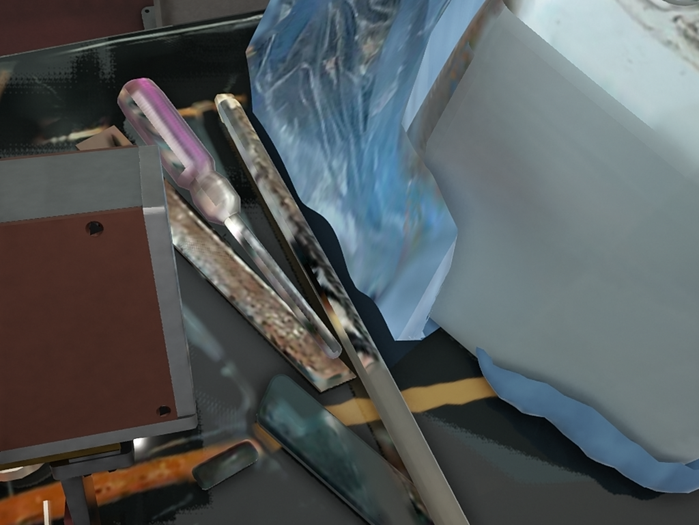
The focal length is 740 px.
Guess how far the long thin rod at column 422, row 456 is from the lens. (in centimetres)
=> 36
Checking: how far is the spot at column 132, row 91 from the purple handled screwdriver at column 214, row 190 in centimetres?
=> 8
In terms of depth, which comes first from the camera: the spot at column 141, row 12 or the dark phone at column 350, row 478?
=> dark phone at column 350, row 478
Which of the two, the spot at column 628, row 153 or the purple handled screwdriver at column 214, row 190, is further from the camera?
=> purple handled screwdriver at column 214, row 190
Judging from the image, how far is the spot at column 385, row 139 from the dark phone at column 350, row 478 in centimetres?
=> 17
